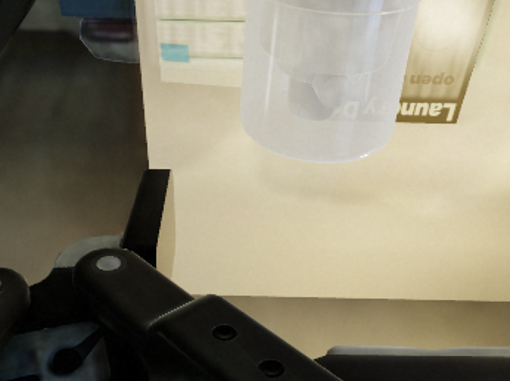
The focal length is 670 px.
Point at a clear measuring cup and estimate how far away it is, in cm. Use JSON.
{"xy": [320, 93], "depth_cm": 23.3}
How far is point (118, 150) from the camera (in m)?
2.123
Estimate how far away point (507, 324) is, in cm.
164.9
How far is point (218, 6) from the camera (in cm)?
114.7
